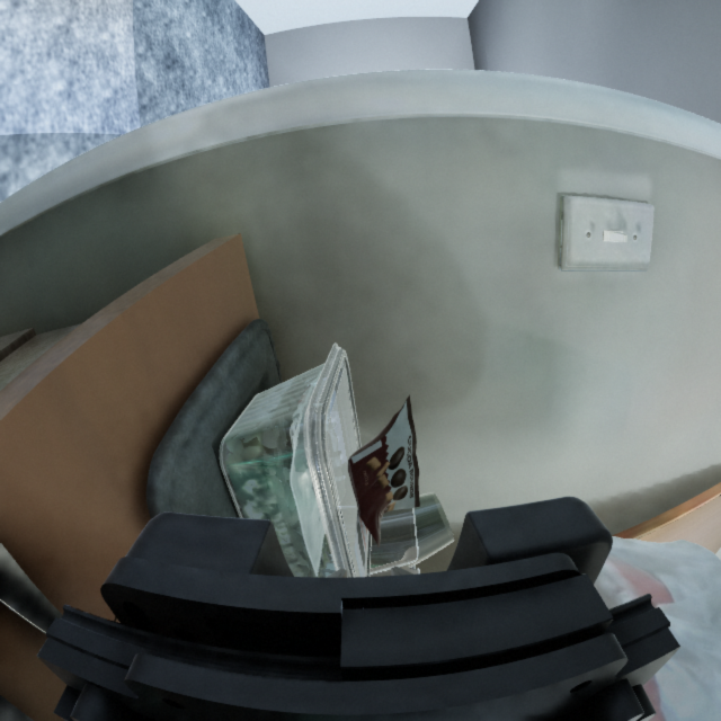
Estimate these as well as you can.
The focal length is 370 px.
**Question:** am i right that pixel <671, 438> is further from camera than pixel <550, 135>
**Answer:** Yes.

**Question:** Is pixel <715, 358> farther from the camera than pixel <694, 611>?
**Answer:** Yes.

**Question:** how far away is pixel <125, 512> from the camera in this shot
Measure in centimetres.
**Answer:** 11.6

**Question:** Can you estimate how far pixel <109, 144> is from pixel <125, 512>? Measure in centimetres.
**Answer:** 32.2

